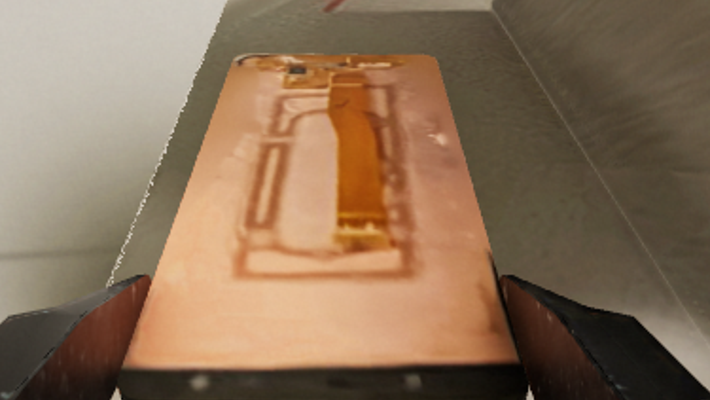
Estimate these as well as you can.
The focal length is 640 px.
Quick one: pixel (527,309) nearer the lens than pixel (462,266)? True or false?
True

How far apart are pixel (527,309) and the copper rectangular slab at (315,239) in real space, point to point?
5.1 cm

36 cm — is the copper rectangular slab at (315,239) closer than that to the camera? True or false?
True

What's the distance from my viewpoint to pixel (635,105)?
14.6 cm

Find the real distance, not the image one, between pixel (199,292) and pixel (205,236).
1.9 cm

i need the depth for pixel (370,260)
14.0 cm

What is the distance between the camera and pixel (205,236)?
14.6 cm

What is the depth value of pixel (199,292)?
13.1 cm

